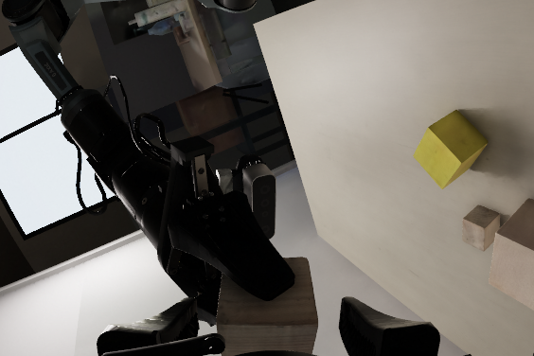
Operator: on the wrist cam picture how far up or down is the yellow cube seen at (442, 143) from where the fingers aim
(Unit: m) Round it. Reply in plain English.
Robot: Viewed through the wrist-mounted camera, the yellow cube seen at (442, 143) is displaced vertically from the gripper's boresight by 0.10 metres up.
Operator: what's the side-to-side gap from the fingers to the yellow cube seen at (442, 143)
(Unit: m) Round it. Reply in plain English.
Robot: Measured left/right from the fingertips, the yellow cube seen at (442, 143) sits 0.20 metres to the right.
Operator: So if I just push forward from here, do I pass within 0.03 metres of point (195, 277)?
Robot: No.
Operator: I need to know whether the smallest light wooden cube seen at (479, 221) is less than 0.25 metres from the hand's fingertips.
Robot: No.
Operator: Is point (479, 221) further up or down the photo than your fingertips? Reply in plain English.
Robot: In the photo, point (479, 221) appears further up.
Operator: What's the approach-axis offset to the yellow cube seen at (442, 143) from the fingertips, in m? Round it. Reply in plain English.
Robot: Along the gripper's pointing direction, the yellow cube seen at (442, 143) lies ahead of the fingertips by 0.18 metres.
